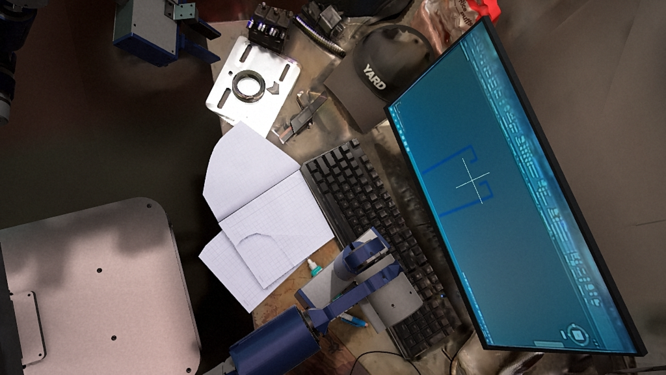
extra camera distance the black switch block at <269, 29> compared to the computer monitor at <499, 184>:
25.0cm
the silver slotted metal plate at <272, 68> or pixel <26, 150> in front:
the silver slotted metal plate at <272, 68>
point-to-point distance pixel <16, 230>–the computer monitor at <499, 184>:
117.4cm
lens-to-pixel <124, 213> distance:
121.2cm
range to pixel <107, 12>:
169.9cm
deeper object, pixel <421, 88> vs pixel <510, 96>:
pixel <421, 88>
pixel <469, 142> z-depth:
70.8cm
the black switch block at <269, 29> to the silver slotted metal plate at <272, 68> straight line:
7.8cm
